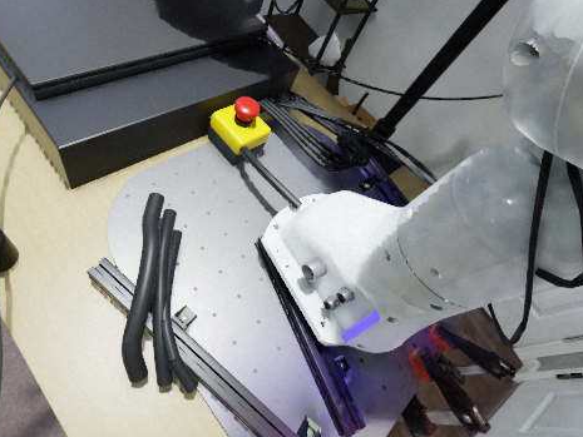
Operator: Find the distance between the emergency stop button @ (248, 132) and the camera. Give it in centimeters.
Robot: 48.6
Operator: Find the distance between the black clamp @ (426, 421) and the camera. Give it in centimeters.
Robot: 49.1
Operator: Find the distance between the spot at (420, 359) and the camera. Give it in centimeters.
Robot: 46.3
Operator: Find the distance between the spot at (375, 172) and the camera. Give it in centimeters.
Robot: 60.0
